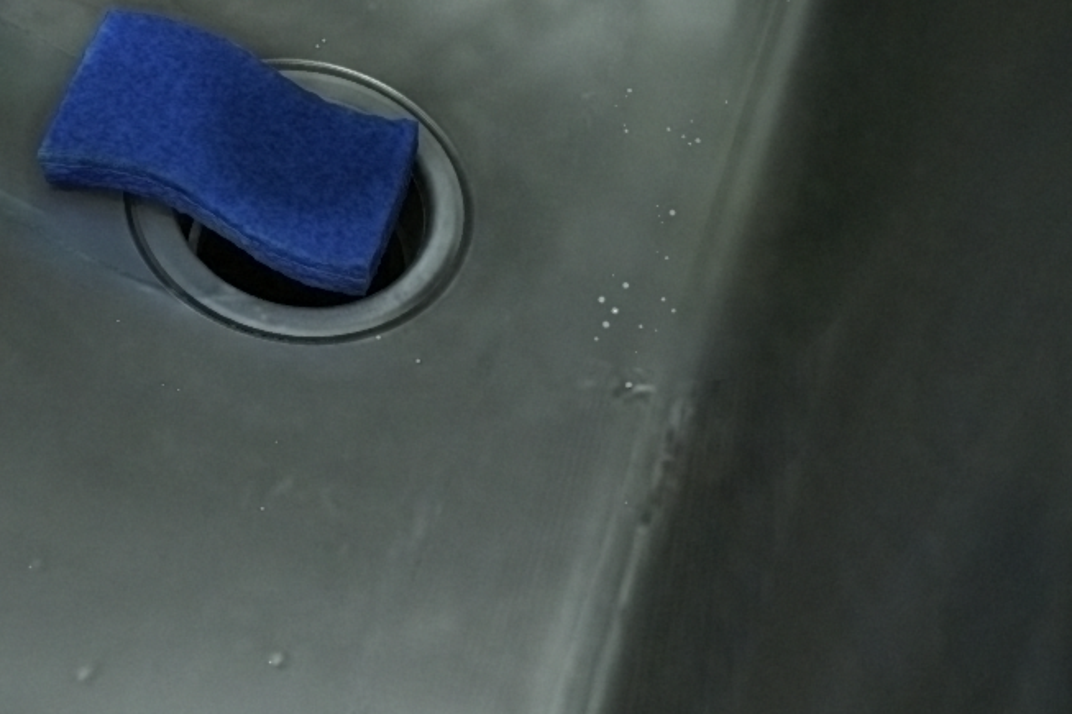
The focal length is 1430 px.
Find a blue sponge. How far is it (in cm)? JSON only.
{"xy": [261, 138], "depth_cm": 49.1}
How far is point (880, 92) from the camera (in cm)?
55.4
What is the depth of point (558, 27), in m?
0.571
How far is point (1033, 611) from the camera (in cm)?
27.1
